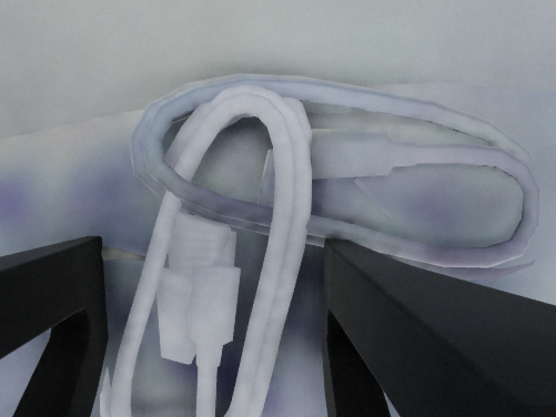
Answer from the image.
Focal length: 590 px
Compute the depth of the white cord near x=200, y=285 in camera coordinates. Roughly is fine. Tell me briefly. Approximately 0.10 meters.
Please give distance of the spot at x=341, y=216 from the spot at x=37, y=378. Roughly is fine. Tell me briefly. 0.05 meters or so.
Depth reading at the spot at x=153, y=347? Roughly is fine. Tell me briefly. Maybe 0.10 meters.
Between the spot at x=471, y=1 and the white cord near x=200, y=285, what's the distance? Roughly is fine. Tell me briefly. My estimate is 0.06 meters.
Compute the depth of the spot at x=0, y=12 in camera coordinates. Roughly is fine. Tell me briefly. I'd say 0.10 meters.
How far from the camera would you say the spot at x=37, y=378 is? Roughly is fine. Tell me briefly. It's roughly 0.09 meters from the lens.
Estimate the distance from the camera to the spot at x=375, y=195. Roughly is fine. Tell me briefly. 0.10 meters or so.
